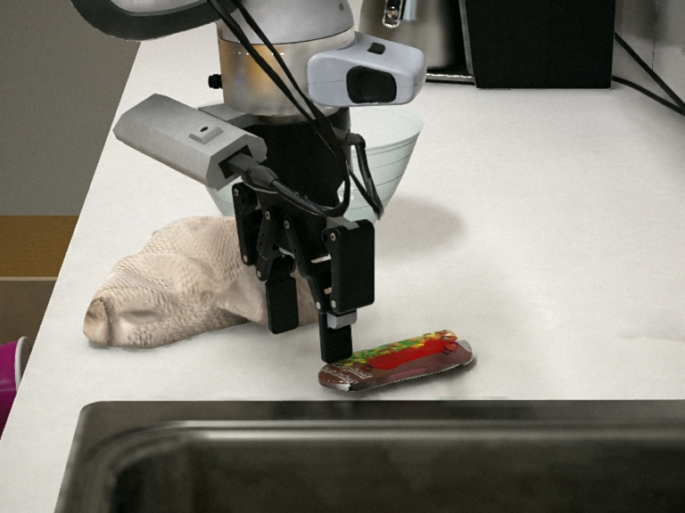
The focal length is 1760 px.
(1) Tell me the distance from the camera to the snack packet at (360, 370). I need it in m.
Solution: 1.160 m
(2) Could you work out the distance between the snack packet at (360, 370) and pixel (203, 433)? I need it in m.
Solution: 0.122 m
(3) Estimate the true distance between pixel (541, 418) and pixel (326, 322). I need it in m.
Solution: 0.155 m
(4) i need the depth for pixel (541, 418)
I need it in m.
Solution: 1.117 m
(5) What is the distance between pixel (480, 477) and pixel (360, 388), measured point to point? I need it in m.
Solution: 0.100 m
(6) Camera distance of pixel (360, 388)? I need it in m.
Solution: 1.149 m
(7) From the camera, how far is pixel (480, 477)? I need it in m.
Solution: 1.110 m
